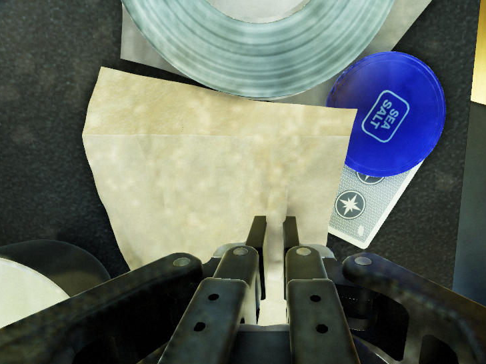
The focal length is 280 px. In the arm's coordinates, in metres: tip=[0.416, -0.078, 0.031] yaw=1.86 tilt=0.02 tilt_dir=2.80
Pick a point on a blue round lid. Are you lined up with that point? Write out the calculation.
Blue round lid: at (410, 124)
Spot straight below the gripper: (277, 189)
Error right in the picture ≈ 0.095 m
Error up in the picture ≈ 0.051 m
Picture right, in the arm's axes = (cos(yaw), sin(yaw)) = (cos(1.86), sin(1.86)) = (-0.285, 0.958)
Picture up, in the arm's axes = (-sin(yaw), cos(yaw)) = (-0.958, -0.285)
Move = error right · picture right + error up · picture up = 0.095 · (-0.285, 0.958) + 0.051 · (-0.958, -0.285) = (-0.076, 0.076) m
Target = tip + move = (0.416, -0.078) + (-0.076, 0.076) = (0.340, -0.002) m
Distance to move = √((-0.076)² + 0.076²) = 0.107 m
Lined up (within 0.02 m)? 0.107 ≥ 0.02, so no
